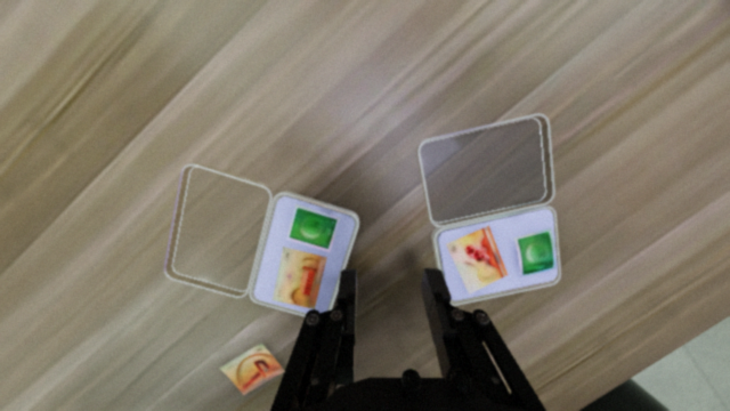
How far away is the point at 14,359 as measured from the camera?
185mm

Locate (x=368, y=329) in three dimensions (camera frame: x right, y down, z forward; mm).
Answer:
(3, 93, 184)

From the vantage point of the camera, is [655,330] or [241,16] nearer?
[241,16]

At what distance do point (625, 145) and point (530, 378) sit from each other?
0.183m

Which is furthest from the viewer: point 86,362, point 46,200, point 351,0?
point 86,362

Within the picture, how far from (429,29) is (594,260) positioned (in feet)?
0.634

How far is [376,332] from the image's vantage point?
18.4 cm

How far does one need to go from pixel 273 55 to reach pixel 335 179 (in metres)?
0.083

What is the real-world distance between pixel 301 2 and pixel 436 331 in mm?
188

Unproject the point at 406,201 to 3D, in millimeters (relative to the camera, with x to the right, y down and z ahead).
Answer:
(28, -3, 165)

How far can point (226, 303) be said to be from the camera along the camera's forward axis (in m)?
0.178

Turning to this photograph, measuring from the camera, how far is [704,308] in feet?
0.602

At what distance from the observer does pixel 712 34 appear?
0.484 ft

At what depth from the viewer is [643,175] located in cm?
16.4

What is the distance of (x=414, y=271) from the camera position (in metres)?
0.175

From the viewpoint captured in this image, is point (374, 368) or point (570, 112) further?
point (374, 368)

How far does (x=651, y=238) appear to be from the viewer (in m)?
0.172
